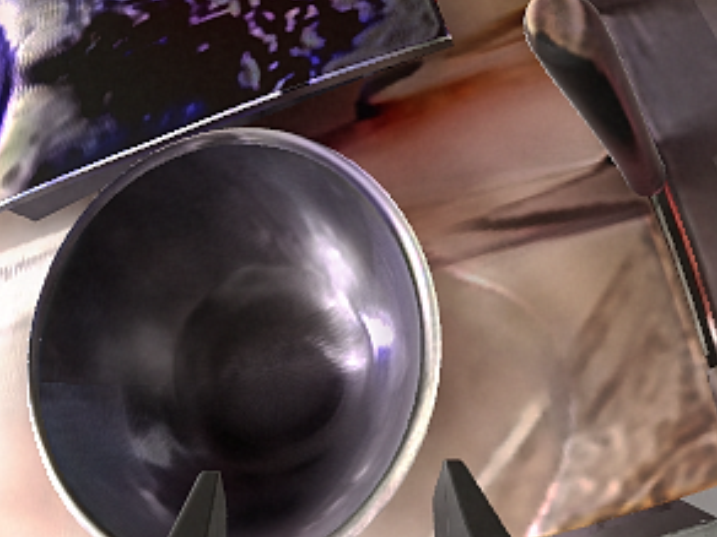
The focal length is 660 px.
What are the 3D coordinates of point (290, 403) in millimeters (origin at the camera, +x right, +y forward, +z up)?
(-32, 309, -64)

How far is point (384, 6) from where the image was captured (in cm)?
29.0

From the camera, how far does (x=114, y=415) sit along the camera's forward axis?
0.297 metres

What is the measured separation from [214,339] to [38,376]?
9.2 cm

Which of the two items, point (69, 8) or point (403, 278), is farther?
point (69, 8)

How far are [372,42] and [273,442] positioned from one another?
192 mm

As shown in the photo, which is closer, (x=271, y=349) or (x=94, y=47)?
(x=271, y=349)

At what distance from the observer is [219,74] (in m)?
0.307

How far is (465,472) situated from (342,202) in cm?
17.8

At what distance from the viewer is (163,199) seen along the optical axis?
296 millimetres

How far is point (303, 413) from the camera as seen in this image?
1.001 ft

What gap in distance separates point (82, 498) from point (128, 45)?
0.775ft

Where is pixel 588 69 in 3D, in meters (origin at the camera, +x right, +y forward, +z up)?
(0.078, 0.208, 0.068)

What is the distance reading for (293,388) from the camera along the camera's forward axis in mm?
310

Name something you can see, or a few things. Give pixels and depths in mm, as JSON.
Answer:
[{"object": "dark cooktop", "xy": [99, 18], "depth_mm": 346}, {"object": "brown handled knife", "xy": [583, 35], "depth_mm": 202}, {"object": "dark steel bowl", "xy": [195, 295], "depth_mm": 326}]

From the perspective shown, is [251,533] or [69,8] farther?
[69,8]

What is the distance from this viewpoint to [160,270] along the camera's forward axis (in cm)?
31.7

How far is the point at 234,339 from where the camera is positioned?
0.325 m
